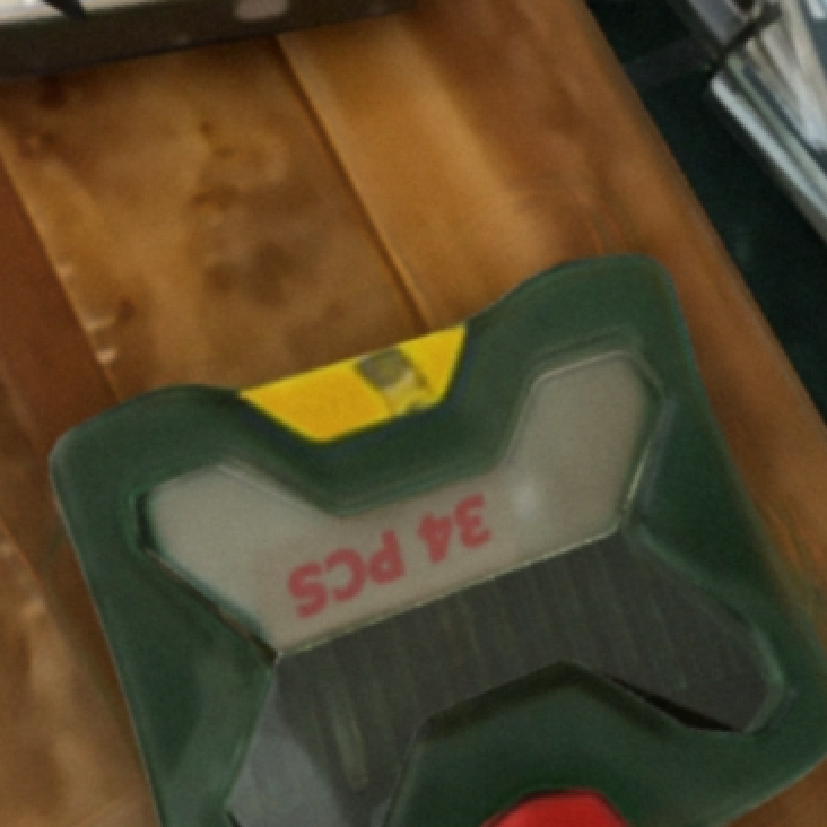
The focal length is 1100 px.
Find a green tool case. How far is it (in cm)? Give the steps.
Position in the image: (333, 758)
Opposite edges: (128, 708), (756, 513)
Size in the image = √((756 − 128)² + (708 − 513)²) = 658 px
Real size ≈ 16.7 cm
Distance = focal length × real size / size in the image = 1100 × 16.7 / 658 = 27.9 cm
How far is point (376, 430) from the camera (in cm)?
28.6
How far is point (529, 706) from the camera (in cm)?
27.4
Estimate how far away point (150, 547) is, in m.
0.28
